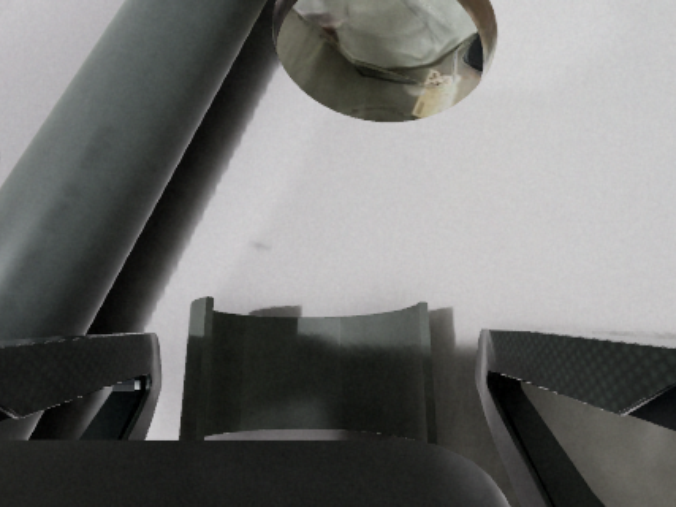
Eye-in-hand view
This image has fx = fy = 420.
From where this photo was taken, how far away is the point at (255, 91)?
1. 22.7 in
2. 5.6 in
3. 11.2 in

2. 5.6 in

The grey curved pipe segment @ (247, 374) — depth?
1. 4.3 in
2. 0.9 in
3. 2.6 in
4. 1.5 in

1. 4.3 in

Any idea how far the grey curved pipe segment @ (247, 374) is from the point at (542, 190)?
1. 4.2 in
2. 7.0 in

1. 4.2 in

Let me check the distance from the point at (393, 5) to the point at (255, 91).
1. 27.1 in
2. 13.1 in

2. 13.1 in

